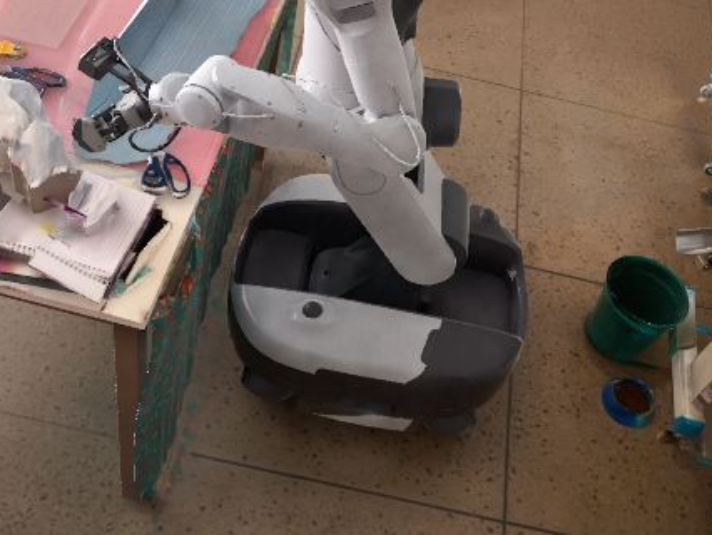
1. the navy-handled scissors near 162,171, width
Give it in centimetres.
8 cm
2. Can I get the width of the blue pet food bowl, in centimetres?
15 cm
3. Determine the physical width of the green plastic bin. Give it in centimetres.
30 cm
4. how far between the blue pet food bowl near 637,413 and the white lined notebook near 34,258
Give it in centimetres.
166 cm
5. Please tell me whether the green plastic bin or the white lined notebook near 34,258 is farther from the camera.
the green plastic bin
